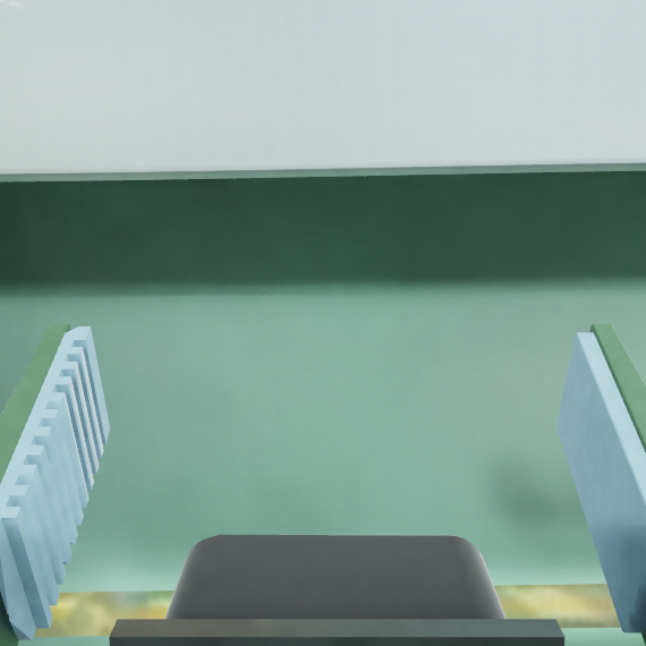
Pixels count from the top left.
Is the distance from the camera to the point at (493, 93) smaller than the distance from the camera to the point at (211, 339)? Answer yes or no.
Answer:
yes
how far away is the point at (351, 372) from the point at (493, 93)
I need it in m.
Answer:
0.700 meters
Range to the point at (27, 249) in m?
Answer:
1.088 meters
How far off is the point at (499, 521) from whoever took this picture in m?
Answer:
1.116 meters
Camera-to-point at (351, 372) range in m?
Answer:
1.101 meters
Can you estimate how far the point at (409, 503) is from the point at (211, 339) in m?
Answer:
0.332 meters
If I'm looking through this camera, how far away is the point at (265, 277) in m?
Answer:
1.091 meters
